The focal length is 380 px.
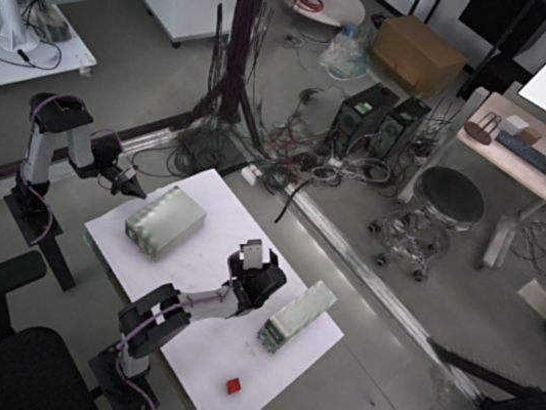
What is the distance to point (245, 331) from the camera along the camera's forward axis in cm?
119.3

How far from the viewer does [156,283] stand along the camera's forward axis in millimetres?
1210

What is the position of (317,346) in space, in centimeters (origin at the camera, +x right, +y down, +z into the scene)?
(14.1, 45.3, 121.9)

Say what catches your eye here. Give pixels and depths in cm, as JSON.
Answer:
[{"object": "grey-green box", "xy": [148, 227], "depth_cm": 122.3}, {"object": "computer", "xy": [355, 120], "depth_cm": 231.3}, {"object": "stool", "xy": [438, 196], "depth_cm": 179.3}]

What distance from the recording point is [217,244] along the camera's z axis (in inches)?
52.67

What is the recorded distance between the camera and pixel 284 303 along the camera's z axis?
127.4 centimetres

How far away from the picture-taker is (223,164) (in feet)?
7.499

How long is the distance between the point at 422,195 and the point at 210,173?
99.6 cm

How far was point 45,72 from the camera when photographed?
222.4cm

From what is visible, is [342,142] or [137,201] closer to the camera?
[137,201]

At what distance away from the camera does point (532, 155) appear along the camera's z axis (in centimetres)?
198.8

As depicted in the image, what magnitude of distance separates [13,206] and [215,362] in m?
0.816

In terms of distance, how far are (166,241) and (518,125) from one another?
189.4cm

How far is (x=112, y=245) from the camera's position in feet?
4.086

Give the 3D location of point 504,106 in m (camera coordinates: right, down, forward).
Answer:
(1.356, -0.579, 2.231)

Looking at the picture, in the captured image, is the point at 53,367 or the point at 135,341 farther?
the point at 53,367

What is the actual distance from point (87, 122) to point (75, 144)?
9.7 cm

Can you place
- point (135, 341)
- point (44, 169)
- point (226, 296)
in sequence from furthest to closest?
point (44, 169), point (226, 296), point (135, 341)
